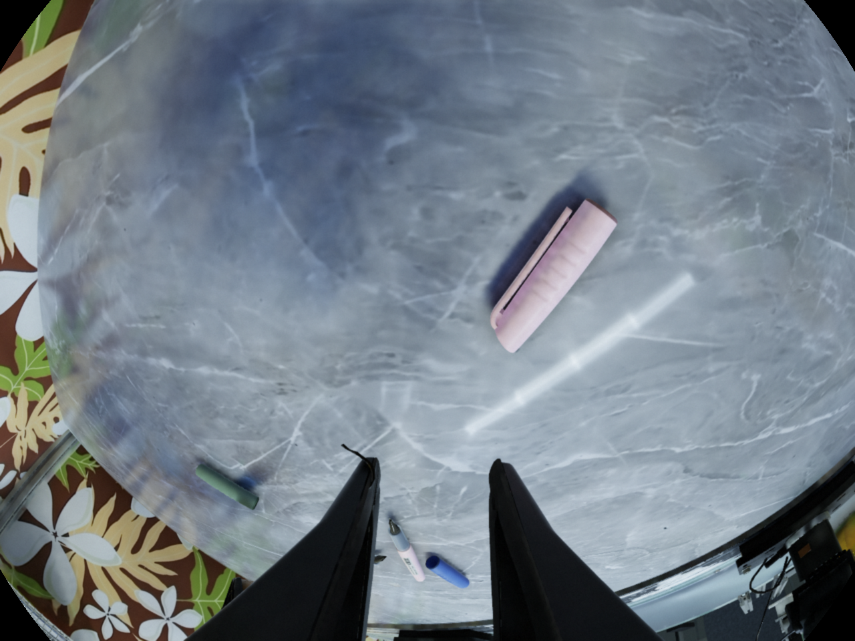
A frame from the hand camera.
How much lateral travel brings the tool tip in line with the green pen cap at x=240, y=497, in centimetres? left by 16.0
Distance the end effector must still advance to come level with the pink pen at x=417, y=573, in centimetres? 5.7
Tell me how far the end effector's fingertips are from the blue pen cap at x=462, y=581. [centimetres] 23.7
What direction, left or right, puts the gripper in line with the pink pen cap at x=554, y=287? right
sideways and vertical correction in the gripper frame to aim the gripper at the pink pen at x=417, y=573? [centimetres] left by 1.3 / down by 22.0
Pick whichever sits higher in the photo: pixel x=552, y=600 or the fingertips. the fingertips
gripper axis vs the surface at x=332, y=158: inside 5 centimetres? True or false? false
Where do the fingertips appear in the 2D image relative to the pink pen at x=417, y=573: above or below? above
